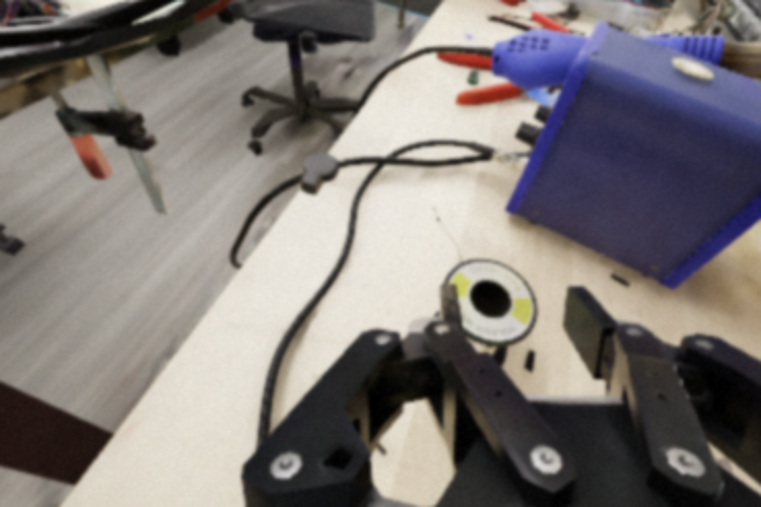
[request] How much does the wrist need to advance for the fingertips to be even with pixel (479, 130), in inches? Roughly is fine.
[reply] 11 in along the approach axis.
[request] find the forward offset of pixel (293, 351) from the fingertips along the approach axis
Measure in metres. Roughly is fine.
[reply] Close to 0.04 m.
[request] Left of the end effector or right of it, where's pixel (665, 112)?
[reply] right
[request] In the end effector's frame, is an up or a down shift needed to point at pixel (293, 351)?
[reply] The gripper should go down.
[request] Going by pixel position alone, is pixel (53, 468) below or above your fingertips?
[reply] Pixel (53, 468) appears below the fingertips in the photo.
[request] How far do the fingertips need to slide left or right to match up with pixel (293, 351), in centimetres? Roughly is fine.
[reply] For pixel (293, 351): 12 cm to the left.
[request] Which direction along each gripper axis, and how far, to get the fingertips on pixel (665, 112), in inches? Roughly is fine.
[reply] You'd move 4 in to the right, 3 in up and 3 in forward.
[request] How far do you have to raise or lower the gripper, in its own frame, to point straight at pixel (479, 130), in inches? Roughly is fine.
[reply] Go 3 in up.
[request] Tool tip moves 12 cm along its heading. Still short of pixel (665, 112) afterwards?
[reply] No.
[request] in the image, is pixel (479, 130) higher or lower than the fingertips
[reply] In the image, pixel (479, 130) appears higher than the fingertips.
